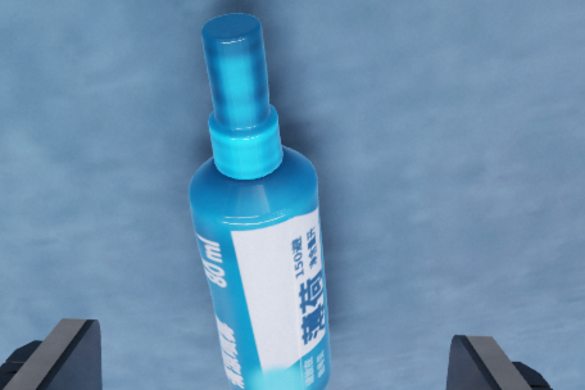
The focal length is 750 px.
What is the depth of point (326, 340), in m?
0.296
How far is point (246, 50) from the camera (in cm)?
21.5
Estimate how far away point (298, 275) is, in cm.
25.9
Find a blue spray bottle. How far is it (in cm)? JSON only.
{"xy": [270, 314], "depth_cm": 26.7}
